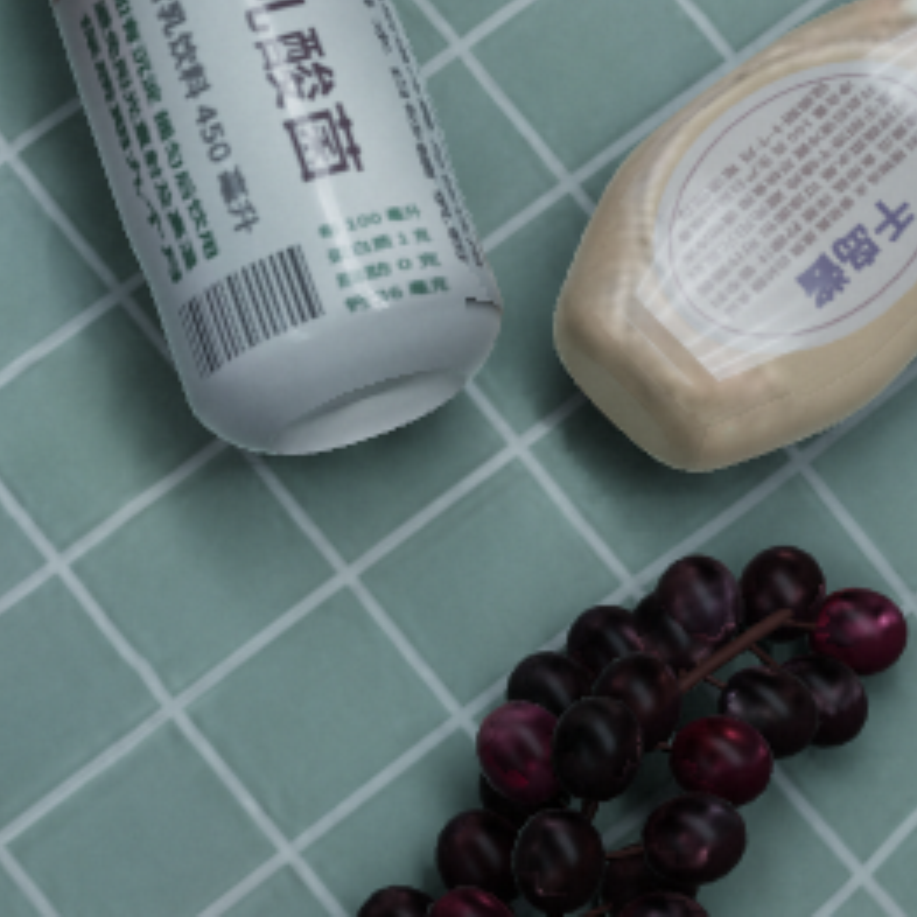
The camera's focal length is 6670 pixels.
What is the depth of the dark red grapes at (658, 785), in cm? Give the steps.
Actual size ~ 6.4 cm
Edges: (515, 666), (741, 854)
Size in the image = sqrt((741 - 515)**2 + (854 - 666)**2) = 294 px
Distance = focal length * actual size / size in the image = 6670 * 6.4 / 294 = 145.2 cm
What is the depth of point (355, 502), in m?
1.421
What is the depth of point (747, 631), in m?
1.410
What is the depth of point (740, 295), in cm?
140.5
